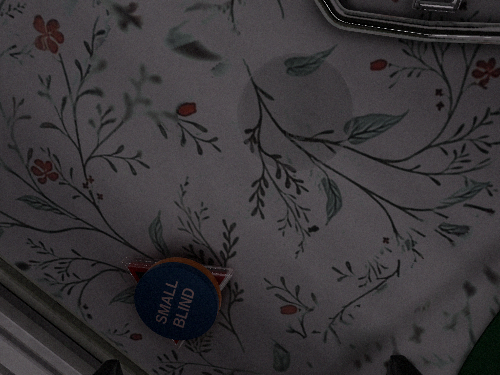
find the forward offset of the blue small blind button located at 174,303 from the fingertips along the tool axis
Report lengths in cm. Roughly 10 centimeters.
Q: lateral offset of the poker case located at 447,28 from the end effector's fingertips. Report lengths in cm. 9 centimeters right.
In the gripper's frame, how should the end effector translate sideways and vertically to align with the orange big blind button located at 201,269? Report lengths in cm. 3 centimeters left, then 6 centimeters down.
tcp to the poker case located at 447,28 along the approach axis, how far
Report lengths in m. Roughly 0.12 meters.
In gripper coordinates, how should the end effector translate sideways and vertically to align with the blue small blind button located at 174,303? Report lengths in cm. 4 centimeters left, then 8 centimeters down.
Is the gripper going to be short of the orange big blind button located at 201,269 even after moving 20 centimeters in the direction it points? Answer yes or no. No.
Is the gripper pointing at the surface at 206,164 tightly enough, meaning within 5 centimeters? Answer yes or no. Yes.
